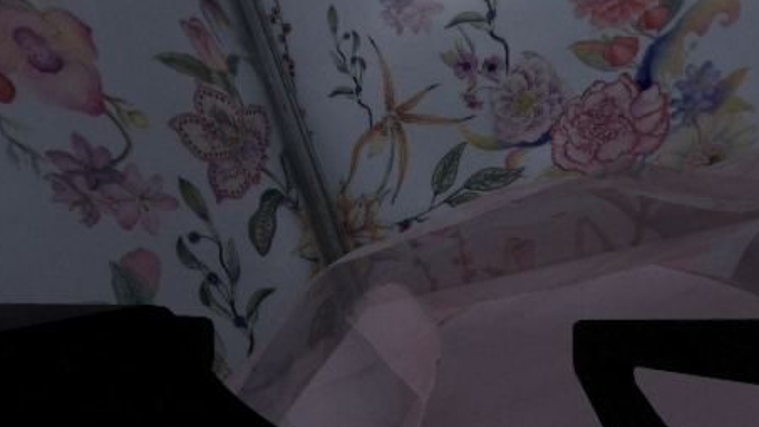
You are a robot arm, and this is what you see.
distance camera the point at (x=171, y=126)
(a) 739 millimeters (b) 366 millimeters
b
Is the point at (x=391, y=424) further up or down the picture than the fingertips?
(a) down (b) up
a
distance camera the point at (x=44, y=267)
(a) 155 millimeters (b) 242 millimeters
b
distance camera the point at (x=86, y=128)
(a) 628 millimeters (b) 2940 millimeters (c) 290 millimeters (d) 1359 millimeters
c
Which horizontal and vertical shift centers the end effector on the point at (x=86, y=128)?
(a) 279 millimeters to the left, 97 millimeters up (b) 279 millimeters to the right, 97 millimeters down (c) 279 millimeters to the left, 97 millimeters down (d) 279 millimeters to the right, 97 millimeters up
a
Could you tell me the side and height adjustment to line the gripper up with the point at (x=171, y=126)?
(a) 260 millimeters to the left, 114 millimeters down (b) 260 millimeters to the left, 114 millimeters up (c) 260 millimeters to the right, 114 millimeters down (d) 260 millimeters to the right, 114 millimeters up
b
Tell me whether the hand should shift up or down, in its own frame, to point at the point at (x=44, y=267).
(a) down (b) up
a
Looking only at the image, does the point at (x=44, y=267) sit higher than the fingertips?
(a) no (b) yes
b
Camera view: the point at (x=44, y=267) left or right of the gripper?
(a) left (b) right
a
